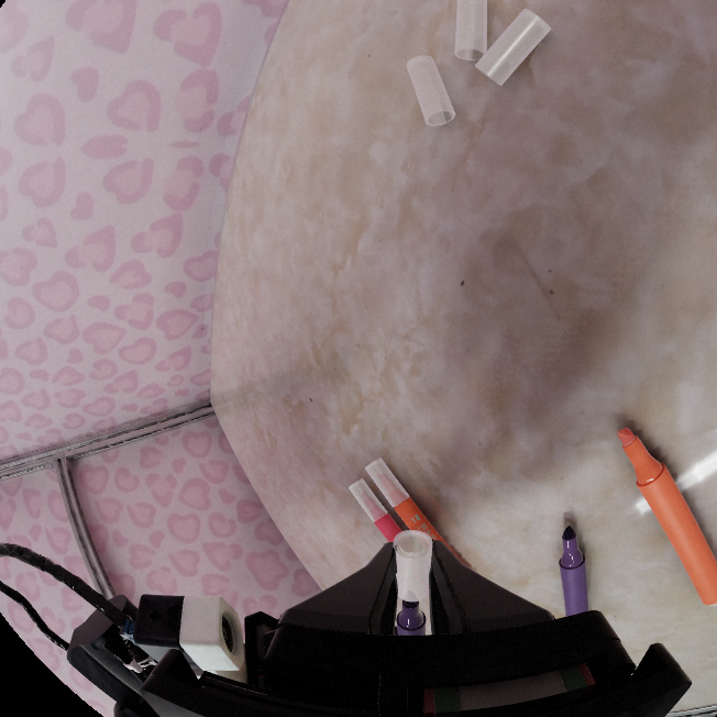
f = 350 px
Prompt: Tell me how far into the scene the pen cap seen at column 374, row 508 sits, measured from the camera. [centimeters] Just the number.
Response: 25.3

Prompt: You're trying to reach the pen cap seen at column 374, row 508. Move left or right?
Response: left

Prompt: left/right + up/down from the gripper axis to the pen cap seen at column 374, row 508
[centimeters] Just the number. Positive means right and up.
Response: -3.0, -5.6

